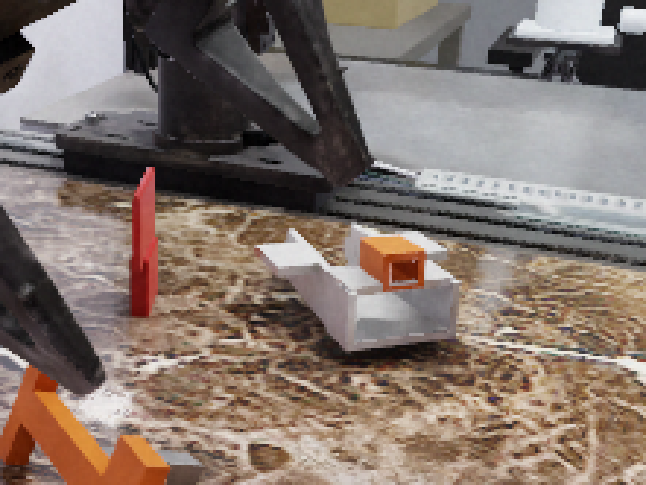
The spot at 308,299 is at a depth of 45.3cm.
The red flat plate seen at 144,270 is at a depth of 42.6cm.
The spot at 621,138 is at a depth of 78.0cm.
The spot at 311,407 is at a depth of 37.5cm.
The spot at 223,30 is at a depth of 26.8cm.
